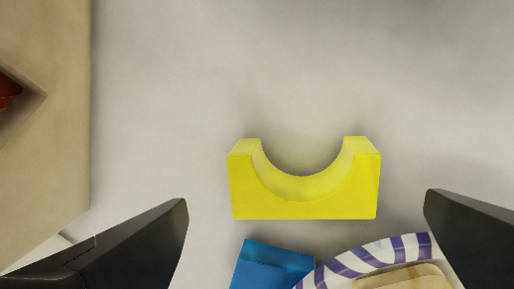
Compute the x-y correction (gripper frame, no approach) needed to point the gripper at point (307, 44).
right by 0.2 cm, up by 5.5 cm
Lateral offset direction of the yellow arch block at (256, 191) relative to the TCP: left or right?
left
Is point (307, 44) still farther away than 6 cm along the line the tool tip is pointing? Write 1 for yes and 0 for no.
0
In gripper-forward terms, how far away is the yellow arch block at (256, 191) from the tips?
1.2 cm
